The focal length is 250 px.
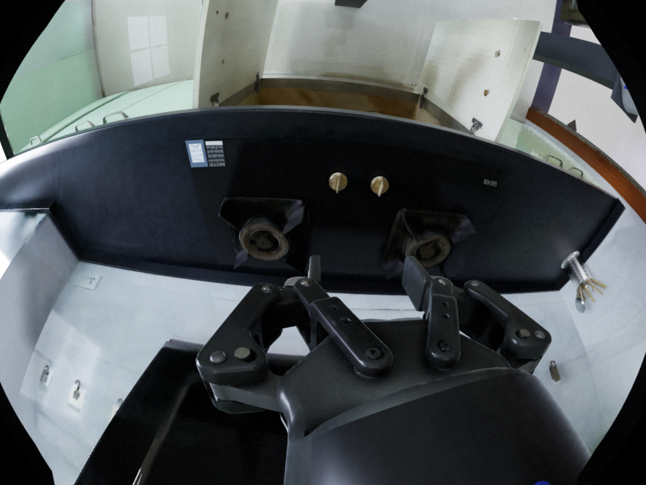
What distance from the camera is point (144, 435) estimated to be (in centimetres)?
27.3

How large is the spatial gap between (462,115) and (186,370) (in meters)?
1.025

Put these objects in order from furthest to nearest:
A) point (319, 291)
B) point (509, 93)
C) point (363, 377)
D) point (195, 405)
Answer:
point (509, 93) > point (195, 405) > point (319, 291) > point (363, 377)

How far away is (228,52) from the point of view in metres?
0.503

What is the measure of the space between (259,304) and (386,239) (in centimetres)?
60.6

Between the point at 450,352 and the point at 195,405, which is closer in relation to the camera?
the point at 450,352

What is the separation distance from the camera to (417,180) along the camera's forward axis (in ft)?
1.773

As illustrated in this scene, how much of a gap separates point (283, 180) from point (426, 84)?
834 mm

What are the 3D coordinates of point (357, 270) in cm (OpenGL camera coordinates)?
(10.7, -8.7, -77.1)

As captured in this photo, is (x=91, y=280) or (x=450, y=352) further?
(x=91, y=280)

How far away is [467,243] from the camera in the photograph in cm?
67.8

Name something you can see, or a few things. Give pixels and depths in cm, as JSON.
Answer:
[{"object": "cabinet door", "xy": [480, 93], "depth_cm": 53.4}, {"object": "pale green panel", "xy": [91, 107], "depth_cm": 72.9}, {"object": "burner grate", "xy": [297, 261], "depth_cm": 68.6}, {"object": "steel utensil holder", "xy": [575, 264], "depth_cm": 68.7}]

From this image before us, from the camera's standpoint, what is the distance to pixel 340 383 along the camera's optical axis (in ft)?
0.217

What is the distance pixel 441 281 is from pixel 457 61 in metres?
0.915

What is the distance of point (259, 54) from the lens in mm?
781

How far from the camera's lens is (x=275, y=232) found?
0.592 m

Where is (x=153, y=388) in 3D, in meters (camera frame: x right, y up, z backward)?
(-0.356, -0.308, -0.383)

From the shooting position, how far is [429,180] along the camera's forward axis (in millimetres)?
537
